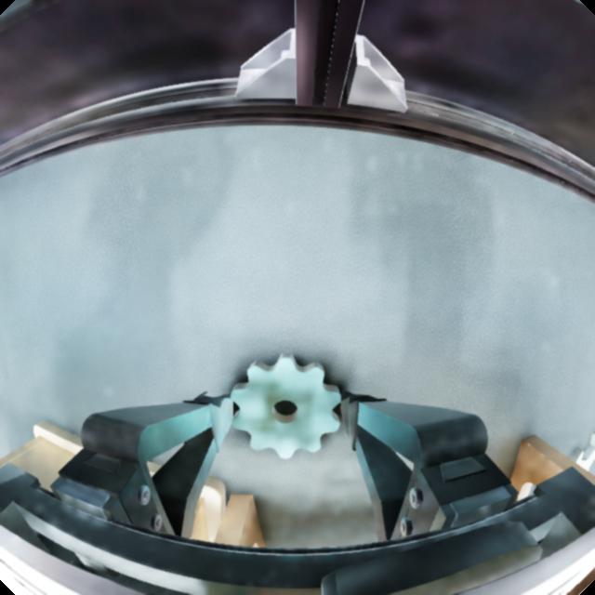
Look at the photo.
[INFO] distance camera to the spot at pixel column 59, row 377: 0.13 m
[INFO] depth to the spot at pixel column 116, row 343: 0.13 m
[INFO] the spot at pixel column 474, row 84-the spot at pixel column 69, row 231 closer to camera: the spot at pixel column 474, row 84
